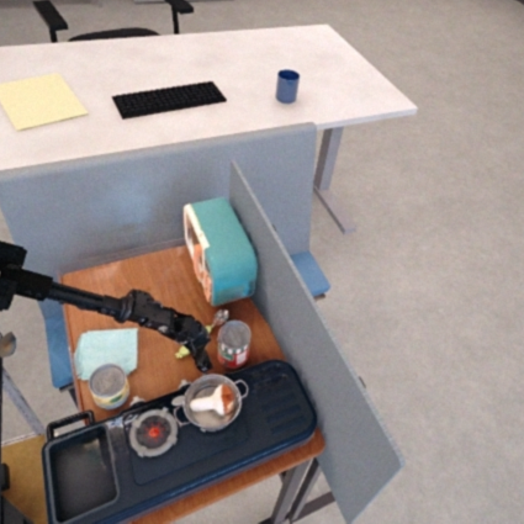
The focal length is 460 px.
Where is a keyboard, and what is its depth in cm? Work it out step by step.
Location: (191, 91)
Edges: (115, 107), (220, 90)
Size in the image = sqrt((220 - 115)^2 + (107 - 90)^2) = 106 px
Physical size: about 35.8 cm
Depth = focal length * physical size / size in the image = 460 * 35.8 / 106 = 155.4 cm
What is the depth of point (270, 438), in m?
0.844
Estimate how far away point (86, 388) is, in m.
0.909
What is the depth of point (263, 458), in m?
0.830
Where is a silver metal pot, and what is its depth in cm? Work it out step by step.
Location: (205, 422)
Edges: (183, 396), (240, 407)
Size in the image = sqrt((240 - 183)^2 + (407 - 396)^2) = 58 px
Physical size: about 10.3 cm
Depth = focal length * physical size / size in the image = 460 * 10.3 / 58 = 81.7 cm
